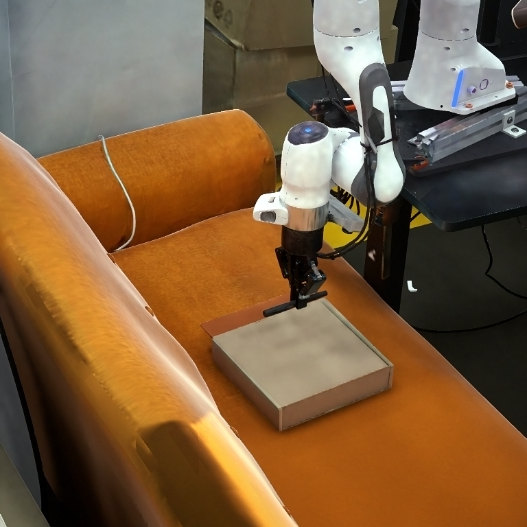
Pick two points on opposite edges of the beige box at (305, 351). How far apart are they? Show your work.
Physical span ≈ 26.0 cm
Edges: (231, 381), (358, 331)
Apparent span = √((358 − 231)² + (381 − 331)²) = 136 px
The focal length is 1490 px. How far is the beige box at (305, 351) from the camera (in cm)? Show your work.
Distance from the camera = focal length × physical span / apparent span = 1490 × 26.0 / 136 = 284.9 cm
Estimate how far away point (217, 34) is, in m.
3.983
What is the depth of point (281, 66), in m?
4.019
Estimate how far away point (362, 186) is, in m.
2.533
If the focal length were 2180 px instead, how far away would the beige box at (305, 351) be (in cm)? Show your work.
Distance from the camera = focal length × physical span / apparent span = 2180 × 26.0 / 136 = 416.8 cm
